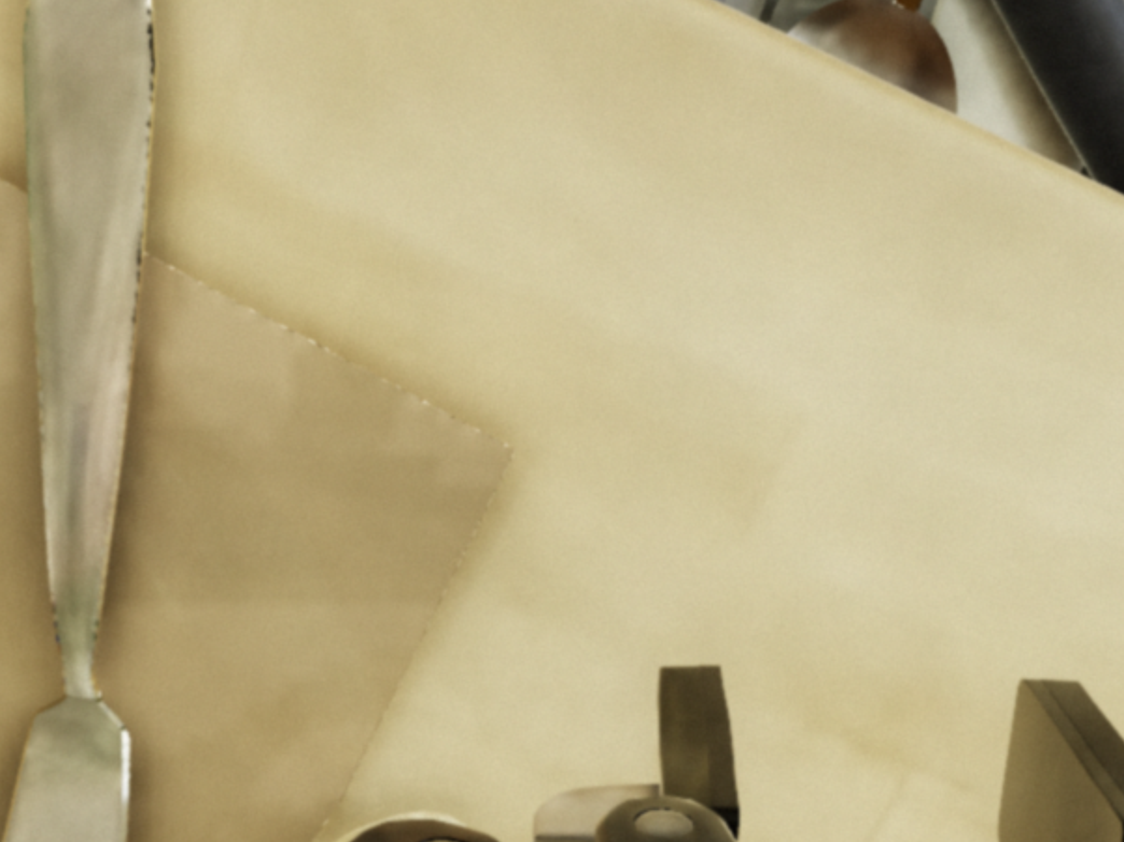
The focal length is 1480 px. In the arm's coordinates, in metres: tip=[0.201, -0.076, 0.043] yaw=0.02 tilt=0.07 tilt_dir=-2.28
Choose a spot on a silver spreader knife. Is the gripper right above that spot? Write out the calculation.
Silver spreader knife: pixel (84, 167)
Spot straight below the gripper: (821, 562)
Offset right in the picture ≈ -0.106 m
Offset up in the picture ≈ 0.053 m
Picture right, in the arm's axes = (cos(yaw), sin(yaw)) = (cos(0.02), sin(0.02)) = (1.000, 0.020)
Picture up, in the arm's axes = (-sin(yaw), cos(yaw)) = (-0.020, 1.000)
Move = offset right · picture right + offset up · picture up = -0.106 · (1.000, 0.020) + 0.053 · (-0.020, 1.000) = (-0.107, 0.051) m
Target = tip + move = (0.201, -0.076) + (-0.107, 0.051) = (0.094, -0.025) m
Length of the move = √((-0.107)² + 0.051²) = 0.119 m
Lined up (within 0.02 m)? 0.119 ≥ 0.02, so no
